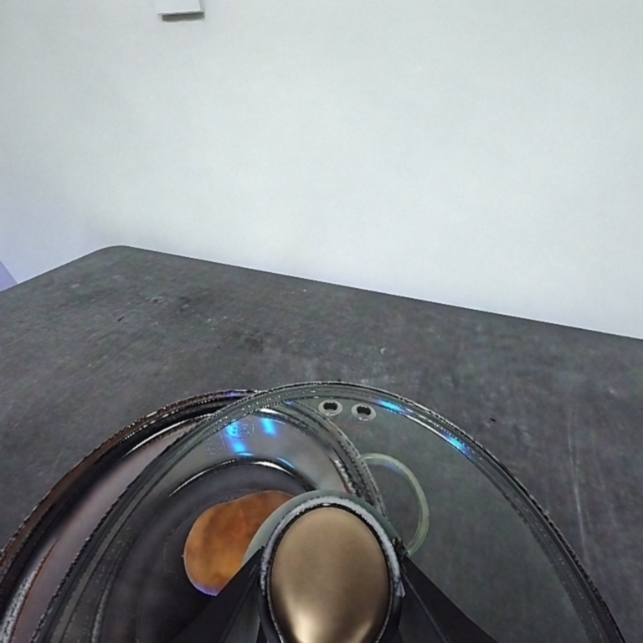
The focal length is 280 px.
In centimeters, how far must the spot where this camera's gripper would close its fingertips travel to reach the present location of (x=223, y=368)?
39.1

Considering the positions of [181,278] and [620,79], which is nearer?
[620,79]

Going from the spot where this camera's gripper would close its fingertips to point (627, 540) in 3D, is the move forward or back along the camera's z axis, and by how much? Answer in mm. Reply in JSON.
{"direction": "forward", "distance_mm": 179}

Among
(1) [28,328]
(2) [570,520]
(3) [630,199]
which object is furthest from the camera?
(1) [28,328]

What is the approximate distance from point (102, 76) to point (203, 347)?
1.950 ft

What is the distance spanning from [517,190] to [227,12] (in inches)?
21.68

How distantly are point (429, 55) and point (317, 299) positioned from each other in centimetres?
43.3

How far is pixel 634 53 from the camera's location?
1.153 ft

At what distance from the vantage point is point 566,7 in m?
0.348

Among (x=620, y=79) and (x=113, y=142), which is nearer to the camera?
(x=620, y=79)

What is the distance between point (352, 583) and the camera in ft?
0.280

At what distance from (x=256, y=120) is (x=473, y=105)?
370mm

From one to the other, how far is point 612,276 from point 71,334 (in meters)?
0.983

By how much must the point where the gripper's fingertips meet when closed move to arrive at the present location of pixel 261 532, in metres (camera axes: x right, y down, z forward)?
(-0.028, -0.003, 0.010)

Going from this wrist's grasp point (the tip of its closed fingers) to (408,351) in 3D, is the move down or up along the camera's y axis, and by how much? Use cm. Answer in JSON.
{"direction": "up", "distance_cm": 3.9}

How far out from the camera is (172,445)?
0.174 meters

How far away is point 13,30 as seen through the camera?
57.5 centimetres

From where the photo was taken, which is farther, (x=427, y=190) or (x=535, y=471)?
(x=427, y=190)

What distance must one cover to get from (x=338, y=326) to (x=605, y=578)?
43.6 centimetres

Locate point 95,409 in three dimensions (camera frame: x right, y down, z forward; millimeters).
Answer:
(-321, 125, 401)

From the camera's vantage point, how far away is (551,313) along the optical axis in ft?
1.865

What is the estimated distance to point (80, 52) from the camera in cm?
55.9

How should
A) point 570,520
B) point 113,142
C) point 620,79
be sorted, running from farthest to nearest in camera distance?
point 113,142, point 620,79, point 570,520

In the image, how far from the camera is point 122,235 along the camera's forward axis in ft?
2.699

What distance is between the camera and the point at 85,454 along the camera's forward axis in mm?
351

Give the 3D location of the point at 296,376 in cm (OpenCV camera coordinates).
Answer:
(-4.0, 8.8, 45.4)

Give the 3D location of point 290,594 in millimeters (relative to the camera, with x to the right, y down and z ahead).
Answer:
(-9, 81, 84)
